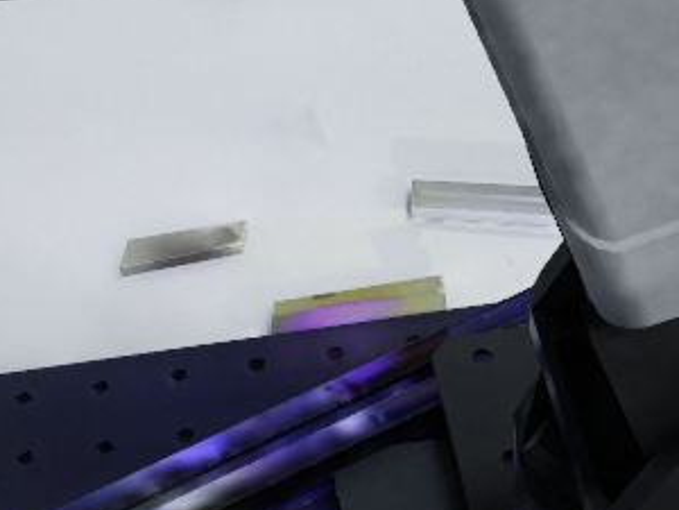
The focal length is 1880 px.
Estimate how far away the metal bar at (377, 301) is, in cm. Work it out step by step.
Actual span ≈ 5.8 cm
Endpoints: (272, 318), (445, 291)
Span in pixels = sqrt((445 - 272)^2 + (318 - 291)^2) = 175 px
Distance = focal length * actual span / span in pixels = 1880 * 5.8 / 175 = 62.3 cm
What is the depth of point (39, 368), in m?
0.619
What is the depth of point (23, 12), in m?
0.783
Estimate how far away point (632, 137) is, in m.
0.358
